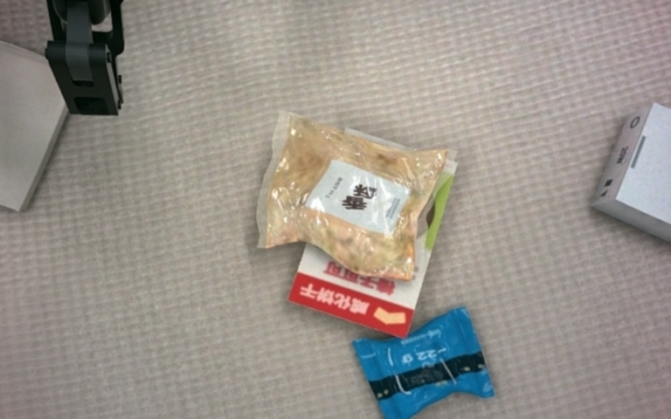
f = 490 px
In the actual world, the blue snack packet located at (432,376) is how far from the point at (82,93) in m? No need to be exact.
0.32 m

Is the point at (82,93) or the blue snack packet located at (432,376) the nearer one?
the point at (82,93)

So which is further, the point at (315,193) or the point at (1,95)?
the point at (1,95)

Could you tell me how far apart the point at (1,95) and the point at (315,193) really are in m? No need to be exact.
0.31 m

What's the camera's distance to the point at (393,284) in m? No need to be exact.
0.39 m

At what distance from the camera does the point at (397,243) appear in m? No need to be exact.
0.36 m

